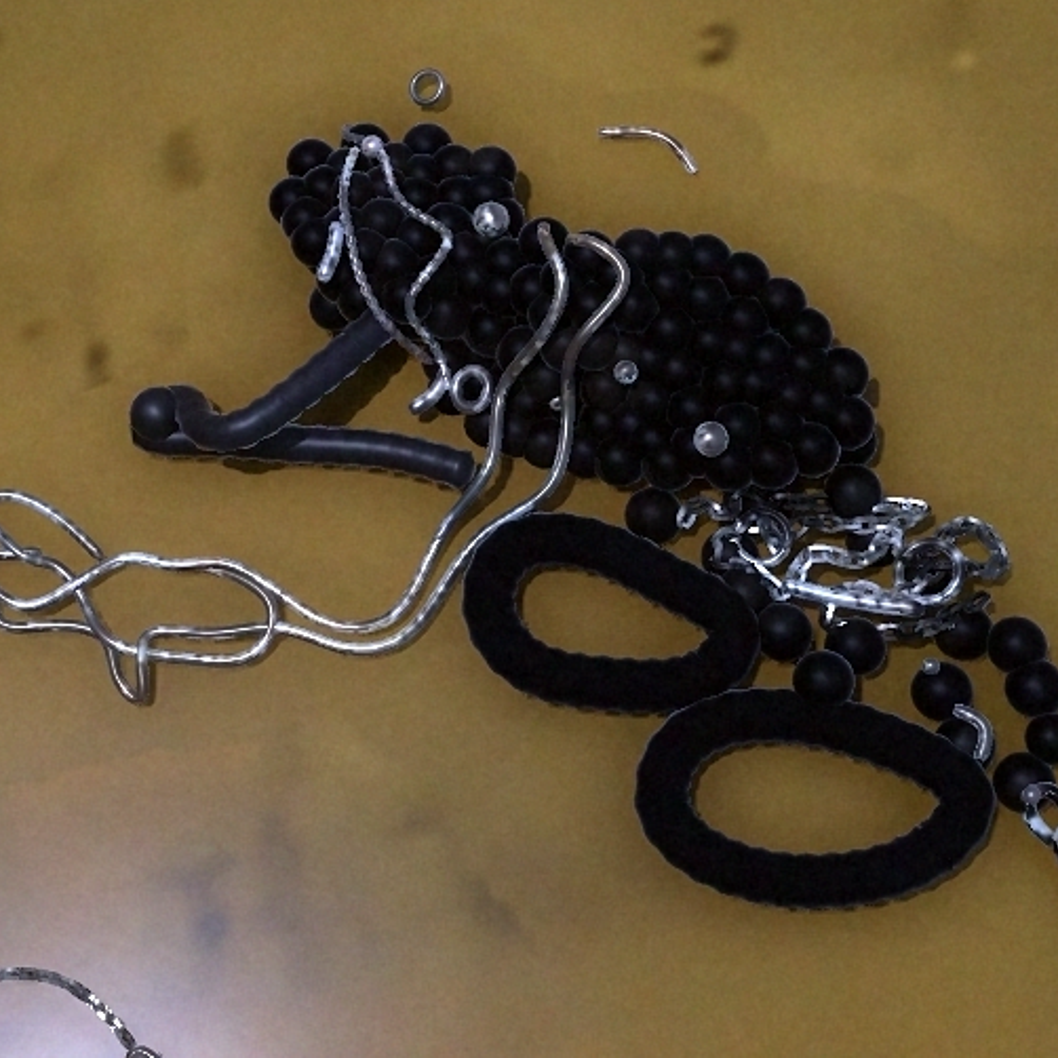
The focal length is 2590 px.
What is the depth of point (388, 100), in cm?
33.2
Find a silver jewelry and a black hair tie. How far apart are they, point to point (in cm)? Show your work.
Silver jewelry: at (116, 645), depth ≈ 30.6 cm
Black hair tie: at (770, 711), depth ≈ 29.3 cm
Gap across the image ≈ 7.5 cm
Depth gap = 30.6 − 29.3 = 1.3 cm
Total distance = √(gap across the image² + depth gap²) = √(7.5² + 1.3²) = 7.6 cm
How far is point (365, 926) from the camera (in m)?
0.295
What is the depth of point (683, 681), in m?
0.295
